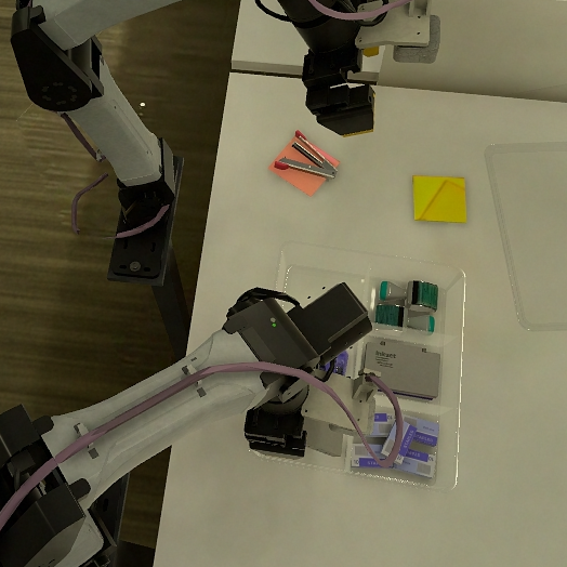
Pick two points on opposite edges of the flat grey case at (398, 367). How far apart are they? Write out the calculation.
Actual size ≈ 9.9 cm
Edge pixels: (363, 362), (439, 374)
Apparent size = √((439 − 363)² + (374 − 362)²) = 77 px
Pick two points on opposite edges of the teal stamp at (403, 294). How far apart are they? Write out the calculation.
Actual size ≈ 8.2 cm
Edge pixels: (378, 293), (437, 297)
Apparent size = √((437 − 378)² + (297 − 293)²) = 59 px
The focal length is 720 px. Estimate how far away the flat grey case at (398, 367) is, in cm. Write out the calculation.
Distance = focal length × actual size ÷ apparent size = 720 × 9.9 ÷ 77 = 92.6 cm
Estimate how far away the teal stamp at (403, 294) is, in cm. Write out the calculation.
Distance = focal length × actual size ÷ apparent size = 720 × 8.2 ÷ 59 = 100.1 cm
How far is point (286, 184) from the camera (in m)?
1.109
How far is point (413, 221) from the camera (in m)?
1.076
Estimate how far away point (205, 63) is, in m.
2.268
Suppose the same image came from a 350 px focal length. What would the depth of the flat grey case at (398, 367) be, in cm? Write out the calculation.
Distance = focal length × actual size ÷ apparent size = 350 × 9.9 ÷ 77 = 45.0 cm
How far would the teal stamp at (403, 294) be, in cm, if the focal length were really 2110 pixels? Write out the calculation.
Distance = focal length × actual size ÷ apparent size = 2110 × 8.2 ÷ 59 = 293.3 cm
